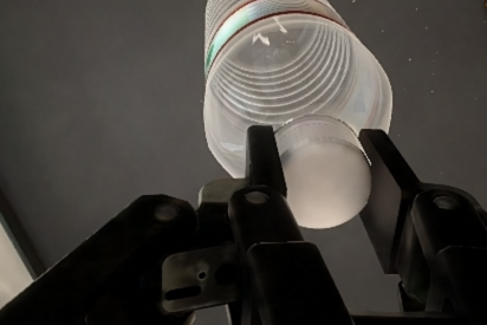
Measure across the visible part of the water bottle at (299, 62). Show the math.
Real size ≈ 5.7 cm
Edge pixels: (204, 72), (373, 55)
Size in pixels = √((373 − 204)² + (72 − 55)²) = 170 px
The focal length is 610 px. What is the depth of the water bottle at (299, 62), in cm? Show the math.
Distance from the camera = focal length × real size ÷ size in pixels = 610 × 5.7 ÷ 170 = 20.5 cm
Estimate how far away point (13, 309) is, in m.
0.092
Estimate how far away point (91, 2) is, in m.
0.390
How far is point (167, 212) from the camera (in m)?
0.117
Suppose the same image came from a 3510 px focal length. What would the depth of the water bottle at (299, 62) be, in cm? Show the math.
Distance from the camera = focal length × real size ÷ size in pixels = 3510 × 5.7 ÷ 170 = 117.7 cm
